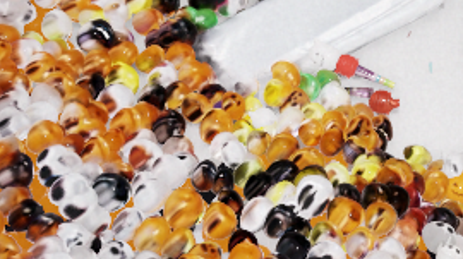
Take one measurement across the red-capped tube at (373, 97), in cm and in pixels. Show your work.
Physical span ≈ 5.7 cm
Edges: (352, 87), (393, 107)
Apparent span = √((393 − 352)² + (107 − 87)²) = 46 px
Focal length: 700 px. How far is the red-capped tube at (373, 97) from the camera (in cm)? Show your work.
Distance from the camera = focal length × physical span / apparent span = 700 × 5.7 / 46 = 86.7 cm
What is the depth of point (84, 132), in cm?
79.8
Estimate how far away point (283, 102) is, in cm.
82.9
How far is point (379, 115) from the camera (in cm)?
82.2
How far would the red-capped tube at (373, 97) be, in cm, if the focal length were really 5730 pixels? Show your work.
Distance from the camera = focal length × physical span / apparent span = 5730 × 5.7 / 46 = 710.0 cm
